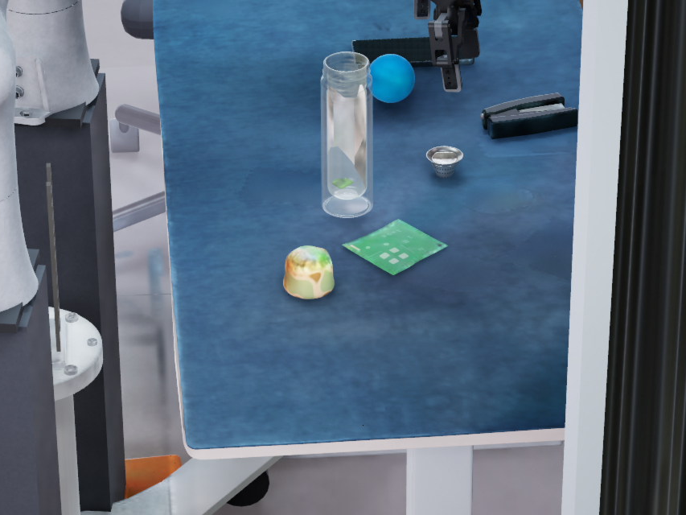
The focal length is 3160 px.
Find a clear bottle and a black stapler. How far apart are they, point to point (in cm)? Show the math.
Clear bottle: at (347, 144), depth ≈ 382.5 cm
Black stapler: at (513, 112), depth ≈ 405.8 cm
Offset across the image ≈ 22.5 cm
Depth offset = 405.8 − 382.5 = 23.3 cm
Distance = √(offset across the image² + depth offset²) = √(22.5² + 23.3²) = 32.4 cm
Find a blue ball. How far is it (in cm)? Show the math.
Position in the image: (392, 78)
Edges: (390, 53), (395, 102)
Size in pixels = √((395 − 390)² + (102 − 53)²) = 49 px
Physical size ≈ 6.3 cm
Distance = focal length × physical size / size in pixels = 3160 × 6.3 / 49 = 406.3 cm
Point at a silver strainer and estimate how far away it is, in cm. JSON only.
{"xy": [438, 157], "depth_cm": 395.7}
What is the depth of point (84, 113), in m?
4.119
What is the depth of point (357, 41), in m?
4.268
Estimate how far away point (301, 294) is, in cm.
371.4
